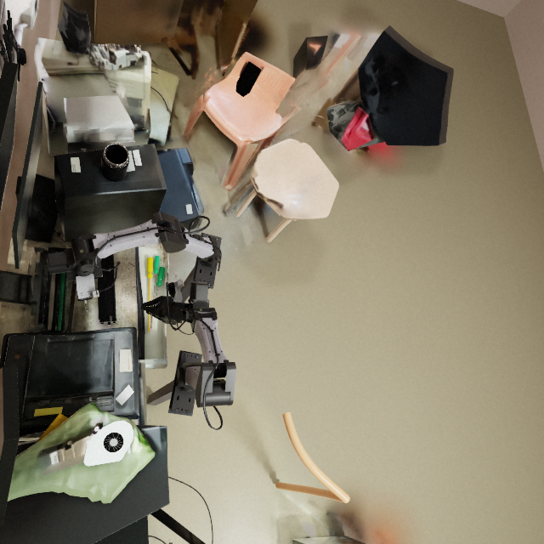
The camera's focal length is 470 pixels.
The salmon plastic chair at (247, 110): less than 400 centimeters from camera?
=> Yes
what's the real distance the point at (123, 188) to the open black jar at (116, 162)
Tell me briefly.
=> It comes to 8 centimeters.
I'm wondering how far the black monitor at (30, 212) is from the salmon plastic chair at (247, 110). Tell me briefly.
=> Around 145 centimeters, point to point.
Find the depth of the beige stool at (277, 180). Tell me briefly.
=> Roughly 241 centimeters from the viewpoint.
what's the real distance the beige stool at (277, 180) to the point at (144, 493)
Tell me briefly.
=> Close to 165 centimeters.
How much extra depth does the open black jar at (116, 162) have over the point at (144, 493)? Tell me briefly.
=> 27 centimeters farther.
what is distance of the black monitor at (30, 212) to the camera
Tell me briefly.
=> The camera is 157 centimeters from the black monitor at (30, 212).
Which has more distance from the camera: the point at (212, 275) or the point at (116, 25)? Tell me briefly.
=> The point at (116, 25) is further away.
